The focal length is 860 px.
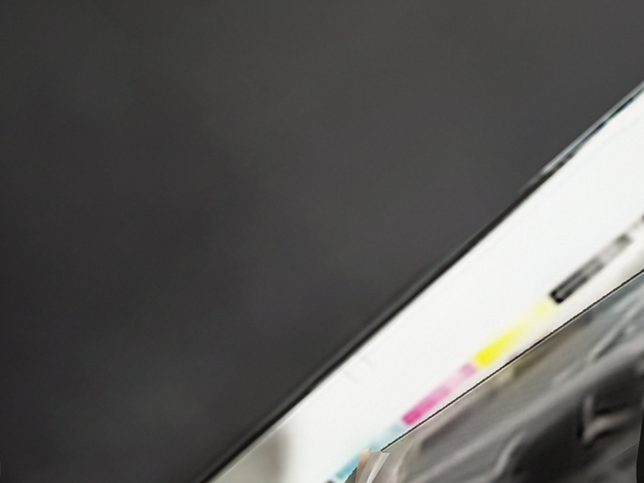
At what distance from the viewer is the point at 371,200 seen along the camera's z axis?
210 mm

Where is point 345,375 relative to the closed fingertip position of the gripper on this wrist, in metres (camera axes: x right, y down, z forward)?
(0.007, 0.014, 0.128)

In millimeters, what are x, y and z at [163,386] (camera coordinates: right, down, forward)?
(-42, 39, 230)

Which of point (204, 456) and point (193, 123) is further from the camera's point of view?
point (204, 456)

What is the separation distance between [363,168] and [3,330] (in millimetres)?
103

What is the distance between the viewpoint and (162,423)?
0.767 ft

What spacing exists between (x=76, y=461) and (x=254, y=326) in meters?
0.065

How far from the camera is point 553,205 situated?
0.210 meters

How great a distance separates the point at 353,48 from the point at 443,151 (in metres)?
0.033

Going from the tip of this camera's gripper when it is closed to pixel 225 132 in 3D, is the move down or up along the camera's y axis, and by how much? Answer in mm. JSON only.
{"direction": "up", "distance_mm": 48}

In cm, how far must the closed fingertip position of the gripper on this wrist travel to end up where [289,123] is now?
11.6

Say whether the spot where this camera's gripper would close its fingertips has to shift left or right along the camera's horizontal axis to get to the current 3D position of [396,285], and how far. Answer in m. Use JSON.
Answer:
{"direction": "right", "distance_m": 0.019}

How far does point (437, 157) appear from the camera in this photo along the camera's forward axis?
0.676ft

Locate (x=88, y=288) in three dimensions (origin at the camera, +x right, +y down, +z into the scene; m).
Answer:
(-0.060, 0.012, 0.221)

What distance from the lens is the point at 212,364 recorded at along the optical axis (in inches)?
8.95

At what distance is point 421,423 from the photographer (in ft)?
0.762

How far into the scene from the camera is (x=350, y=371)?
22.7 centimetres

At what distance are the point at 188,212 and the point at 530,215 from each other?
8.5cm

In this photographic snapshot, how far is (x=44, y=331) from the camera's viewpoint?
0.739 ft

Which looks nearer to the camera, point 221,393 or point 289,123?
point 289,123

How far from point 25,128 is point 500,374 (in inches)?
5.23

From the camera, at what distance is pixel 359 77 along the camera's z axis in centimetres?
20.0

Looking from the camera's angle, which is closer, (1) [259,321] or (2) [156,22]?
(2) [156,22]

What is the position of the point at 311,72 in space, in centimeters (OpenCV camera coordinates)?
(-0.2, -3.9, 20.0)
